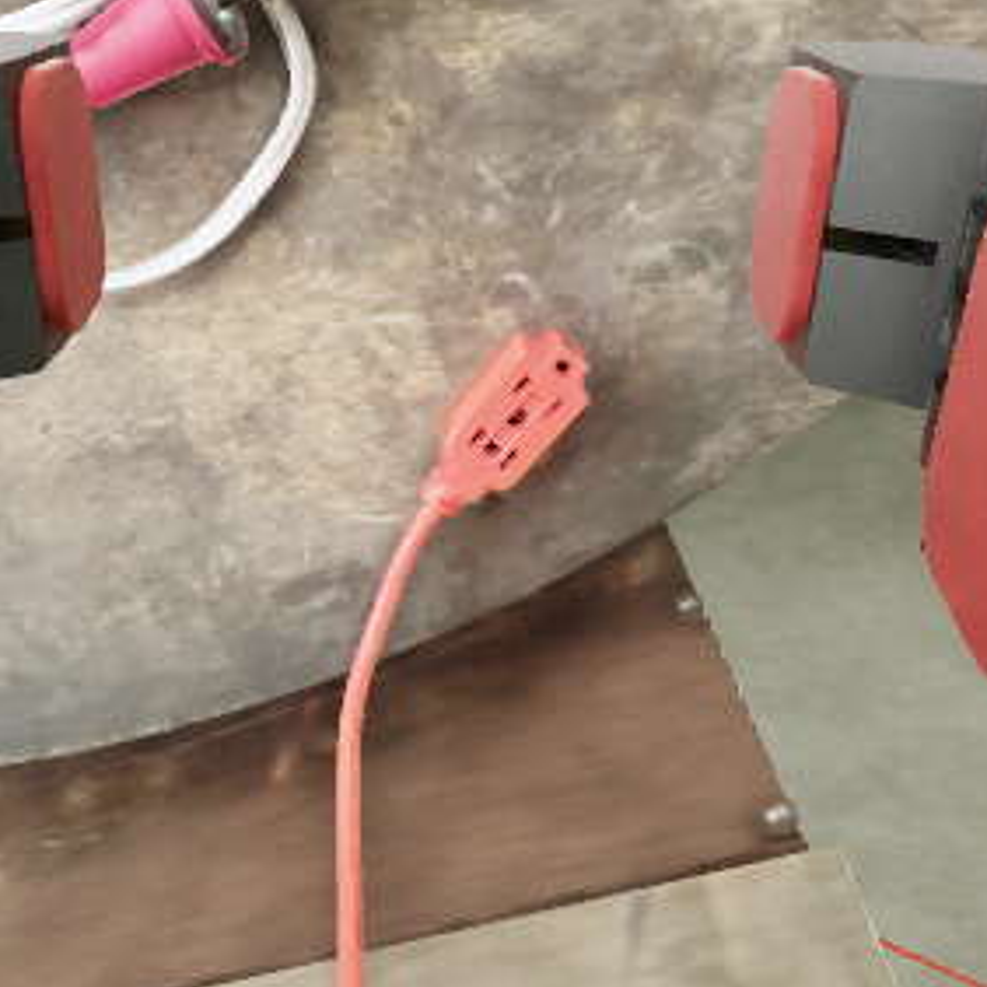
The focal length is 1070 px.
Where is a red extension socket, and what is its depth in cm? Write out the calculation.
Location: (491, 425)
Edges: (434, 510), (573, 343)
Apparent size = sqrt((573 - 434)**2 + (510 - 343)**2) = 217 px
Real size ~ 6.8 cm
Depth = focal length * real size / apparent size = 1070 * 6.8 / 217 = 33.5 cm
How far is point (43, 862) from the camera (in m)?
0.440
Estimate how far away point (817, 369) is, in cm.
13.5
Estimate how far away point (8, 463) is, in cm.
35.2
